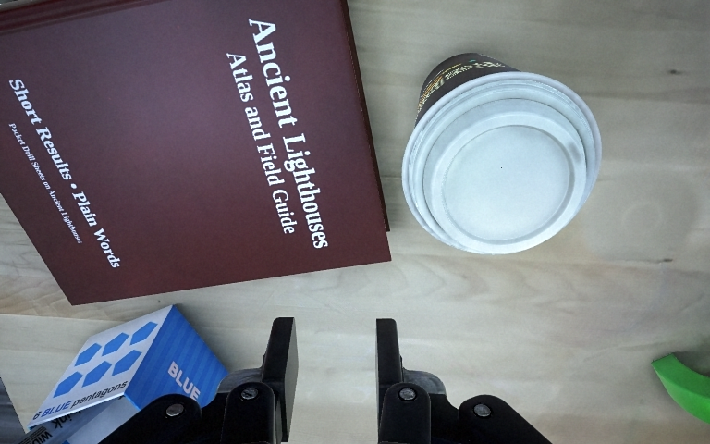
Question: How much should the end effector move right or left, up or down, and forward or back to get to the spot at pixel (42,123)? Roughly is fine.
Answer: 0.18 m to the left; 0.05 m up; 0.15 m forward

Question: The spot at pixel (105,17) or the spot at pixel (217,317) — which is the hand nearer to?
Answer: the spot at pixel (105,17)

